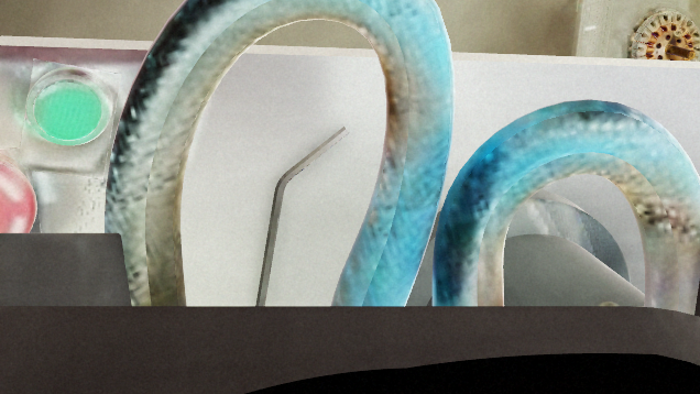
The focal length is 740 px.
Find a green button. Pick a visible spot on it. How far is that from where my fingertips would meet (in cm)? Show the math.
Where the fingertips would meet: pixel (414, 282), depth ~ 9.8 cm
Green button: pixel (73, 108), depth ~ 27.3 cm
Ahead = object depth - fingertip depth = 27.3 - 9.8 = 17.5 cm
Right of the fingertips ~ -12.9 cm
Down from the fingertips ~ -1.9 cm
Straight-line distance = sqrt(ahead**2 + right**2 + down**2) = sqrt(17.5**2 + (-12.9)**2 + (-1.9)**2) = 21.8 cm
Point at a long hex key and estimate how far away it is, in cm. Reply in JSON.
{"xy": [340, 134], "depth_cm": 31.5}
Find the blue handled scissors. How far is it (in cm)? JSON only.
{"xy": [417, 135], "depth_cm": 8.7}
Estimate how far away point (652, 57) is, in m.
1.28
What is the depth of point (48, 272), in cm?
7.4
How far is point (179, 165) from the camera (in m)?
0.09
